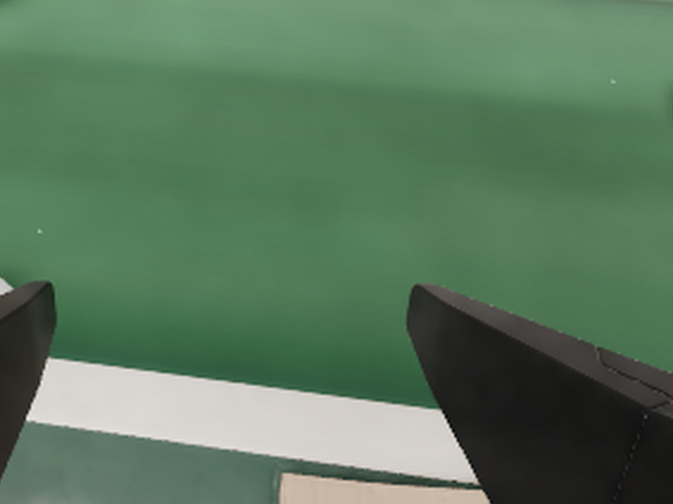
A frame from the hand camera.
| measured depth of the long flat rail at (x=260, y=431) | 33 centimeters. |
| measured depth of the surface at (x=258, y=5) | 46 centimeters. |
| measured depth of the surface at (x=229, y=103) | 41 centimeters. |
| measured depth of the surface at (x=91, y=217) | 35 centimeters. |
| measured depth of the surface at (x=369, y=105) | 44 centimeters. |
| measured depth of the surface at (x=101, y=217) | 35 centimeters. |
